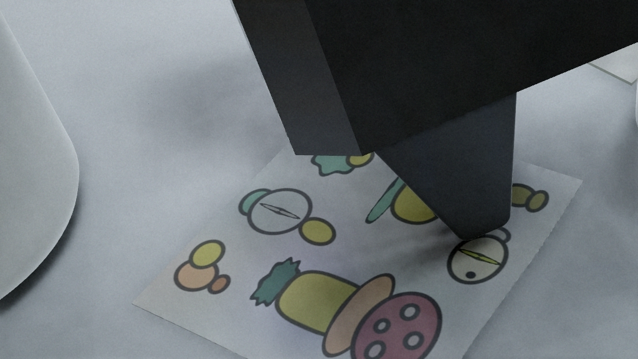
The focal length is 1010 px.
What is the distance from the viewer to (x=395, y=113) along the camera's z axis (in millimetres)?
91

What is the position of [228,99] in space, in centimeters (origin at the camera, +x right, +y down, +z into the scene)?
(-2.4, -2.1, 26.1)

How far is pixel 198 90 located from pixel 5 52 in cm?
6.5

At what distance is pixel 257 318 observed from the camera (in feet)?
0.660

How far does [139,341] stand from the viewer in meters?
0.205

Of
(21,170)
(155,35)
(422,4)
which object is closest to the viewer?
(422,4)

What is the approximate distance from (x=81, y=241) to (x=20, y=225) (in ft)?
0.062

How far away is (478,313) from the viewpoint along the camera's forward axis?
19.3cm

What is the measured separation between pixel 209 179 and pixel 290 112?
0.147 m

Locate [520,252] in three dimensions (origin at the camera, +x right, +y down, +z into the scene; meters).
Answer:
(0.041, 0.015, 0.204)

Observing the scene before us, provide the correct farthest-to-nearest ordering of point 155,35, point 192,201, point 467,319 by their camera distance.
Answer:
1. point 155,35
2. point 192,201
3. point 467,319

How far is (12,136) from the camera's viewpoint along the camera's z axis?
0.210 meters

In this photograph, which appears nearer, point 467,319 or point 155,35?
point 467,319

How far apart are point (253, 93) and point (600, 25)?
0.176 meters

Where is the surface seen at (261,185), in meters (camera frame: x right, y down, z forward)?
(-0.013, 0.001, 0.231)

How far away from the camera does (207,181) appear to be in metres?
0.239

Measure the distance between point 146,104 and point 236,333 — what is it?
3.46 inches

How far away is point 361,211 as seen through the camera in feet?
0.720

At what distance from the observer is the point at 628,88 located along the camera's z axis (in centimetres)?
24.0

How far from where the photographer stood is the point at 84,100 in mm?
271

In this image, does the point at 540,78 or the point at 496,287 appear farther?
the point at 496,287

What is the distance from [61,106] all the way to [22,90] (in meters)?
0.056

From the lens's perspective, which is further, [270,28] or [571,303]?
[571,303]
